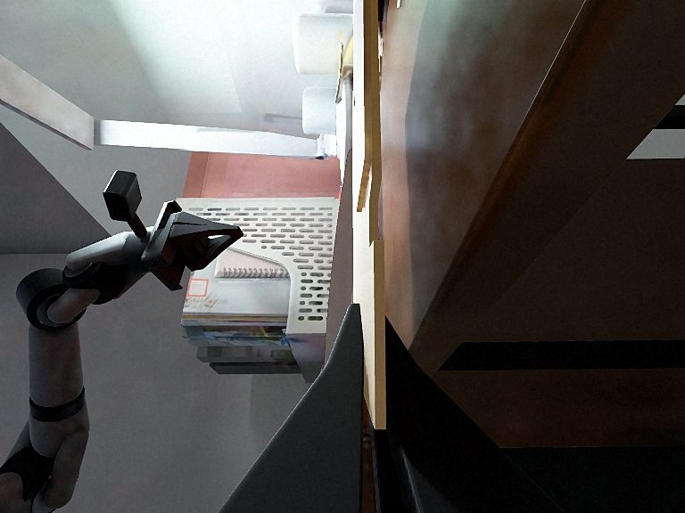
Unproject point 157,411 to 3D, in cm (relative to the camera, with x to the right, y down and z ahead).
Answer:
(-47.8, 39.9, 105.5)

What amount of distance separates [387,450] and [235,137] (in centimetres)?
59.3

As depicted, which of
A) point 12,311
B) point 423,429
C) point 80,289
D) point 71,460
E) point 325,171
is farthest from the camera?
point 12,311

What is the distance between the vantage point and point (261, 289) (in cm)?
65.0

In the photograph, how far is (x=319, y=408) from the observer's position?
0.231ft

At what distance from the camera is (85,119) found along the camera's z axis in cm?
54.9

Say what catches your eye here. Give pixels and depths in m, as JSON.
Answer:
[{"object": "white desk lamp", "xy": [87, 134], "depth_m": 0.555}, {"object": "white plastic file tray", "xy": [308, 347], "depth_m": 0.658}]

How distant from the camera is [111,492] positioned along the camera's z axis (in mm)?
969

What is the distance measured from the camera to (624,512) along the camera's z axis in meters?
0.482

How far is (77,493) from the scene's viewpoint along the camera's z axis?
3.176ft

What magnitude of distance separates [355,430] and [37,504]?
711mm

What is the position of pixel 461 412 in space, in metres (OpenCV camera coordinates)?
(0.020, 0.027, 0.069)

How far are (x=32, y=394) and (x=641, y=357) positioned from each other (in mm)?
787

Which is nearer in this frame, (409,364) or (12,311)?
(409,364)

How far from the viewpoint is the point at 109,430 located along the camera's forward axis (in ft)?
3.390

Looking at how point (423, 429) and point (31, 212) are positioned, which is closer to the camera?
point (423, 429)

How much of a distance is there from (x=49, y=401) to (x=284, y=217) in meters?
0.422

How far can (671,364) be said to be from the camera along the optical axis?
1.702 ft
